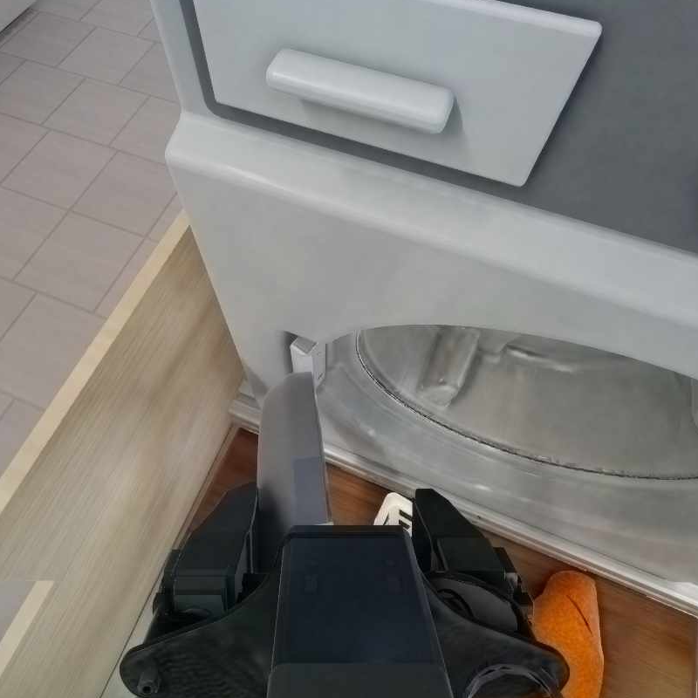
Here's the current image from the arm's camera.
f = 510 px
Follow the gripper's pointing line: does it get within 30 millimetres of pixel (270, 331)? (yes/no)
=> no
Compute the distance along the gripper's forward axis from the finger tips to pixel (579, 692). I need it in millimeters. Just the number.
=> 163
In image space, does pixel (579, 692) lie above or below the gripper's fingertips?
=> below
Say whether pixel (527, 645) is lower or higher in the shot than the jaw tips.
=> lower
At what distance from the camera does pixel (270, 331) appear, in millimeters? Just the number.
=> 288
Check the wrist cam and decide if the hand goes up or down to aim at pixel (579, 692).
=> down
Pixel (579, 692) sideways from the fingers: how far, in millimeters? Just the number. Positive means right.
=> 195
